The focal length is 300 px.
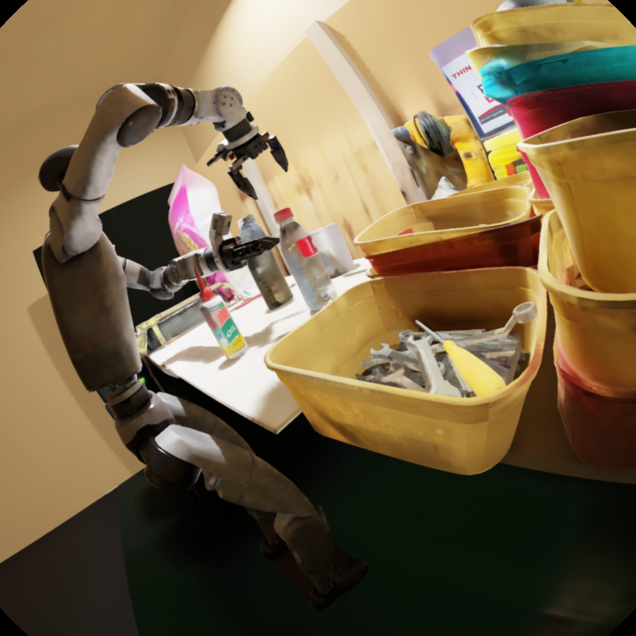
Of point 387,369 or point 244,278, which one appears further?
point 244,278

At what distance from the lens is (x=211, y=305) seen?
1.548 feet

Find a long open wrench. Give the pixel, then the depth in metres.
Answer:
(428, 358), 0.227 metres

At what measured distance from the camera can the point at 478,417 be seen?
117mm

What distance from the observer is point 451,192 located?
0.592 m

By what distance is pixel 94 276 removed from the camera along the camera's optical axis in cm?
37.3

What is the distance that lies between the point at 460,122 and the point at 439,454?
25.84 inches

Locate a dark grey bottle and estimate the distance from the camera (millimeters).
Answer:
(272, 291), 702 millimeters

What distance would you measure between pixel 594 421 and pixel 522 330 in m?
0.150

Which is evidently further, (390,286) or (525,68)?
(390,286)

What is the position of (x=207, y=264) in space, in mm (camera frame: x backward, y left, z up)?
(-535, 211, 103)

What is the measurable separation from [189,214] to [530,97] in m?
1.130

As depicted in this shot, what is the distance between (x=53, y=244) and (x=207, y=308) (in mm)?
281

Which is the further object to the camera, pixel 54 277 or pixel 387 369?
pixel 54 277

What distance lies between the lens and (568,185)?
2.90 inches

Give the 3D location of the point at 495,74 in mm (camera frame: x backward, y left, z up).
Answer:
(-148, -141, 193)

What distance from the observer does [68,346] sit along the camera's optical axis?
353 mm

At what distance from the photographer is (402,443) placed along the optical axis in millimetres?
169

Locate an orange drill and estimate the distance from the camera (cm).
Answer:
[474,156], 50.0 cm

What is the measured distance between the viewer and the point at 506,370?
7.20 inches
